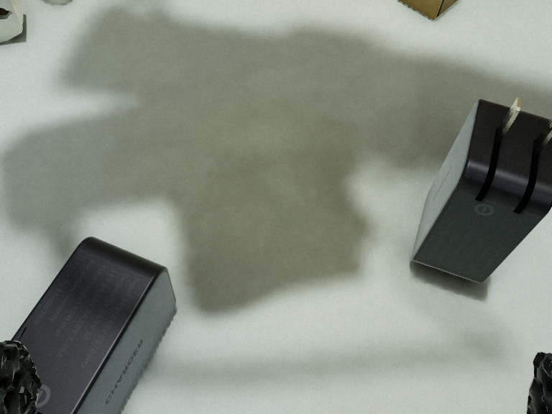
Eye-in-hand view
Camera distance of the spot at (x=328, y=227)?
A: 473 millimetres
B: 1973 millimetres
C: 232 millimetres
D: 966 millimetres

C

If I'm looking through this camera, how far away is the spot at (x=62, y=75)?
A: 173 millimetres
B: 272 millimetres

B

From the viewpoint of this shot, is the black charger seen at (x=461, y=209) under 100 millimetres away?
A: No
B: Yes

A

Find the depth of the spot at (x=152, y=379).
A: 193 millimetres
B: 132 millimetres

A

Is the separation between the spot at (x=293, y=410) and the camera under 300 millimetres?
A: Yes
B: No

A

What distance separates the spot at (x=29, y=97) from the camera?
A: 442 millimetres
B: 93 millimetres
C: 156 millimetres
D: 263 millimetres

D

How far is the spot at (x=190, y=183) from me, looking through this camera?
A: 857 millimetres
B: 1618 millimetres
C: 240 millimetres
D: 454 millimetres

C

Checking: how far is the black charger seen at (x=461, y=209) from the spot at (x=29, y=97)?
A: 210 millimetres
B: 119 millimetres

A

